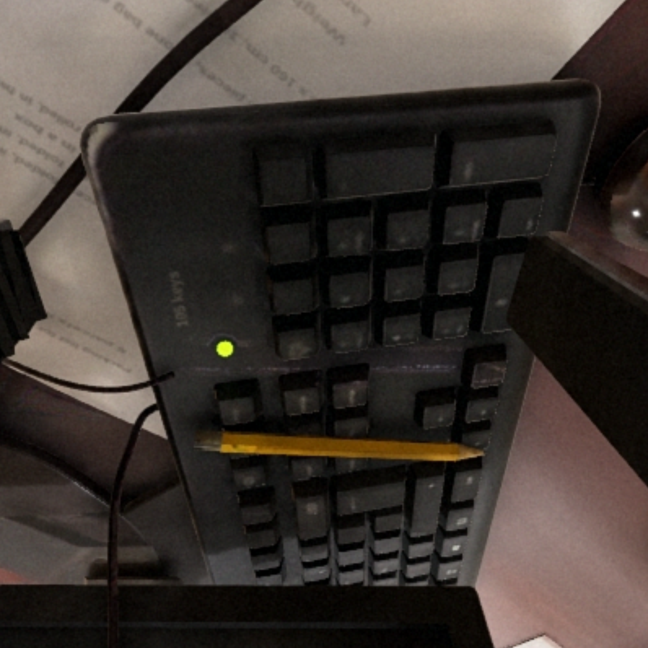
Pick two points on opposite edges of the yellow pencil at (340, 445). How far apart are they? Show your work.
Physical size ≈ 12.5 cm
Opposite edges: (195, 440), (486, 452)
Size in pixels = √((486 − 195)² + (452 − 440)²) = 291 px
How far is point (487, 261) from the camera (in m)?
0.149
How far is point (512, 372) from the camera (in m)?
0.183
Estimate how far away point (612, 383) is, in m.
0.061
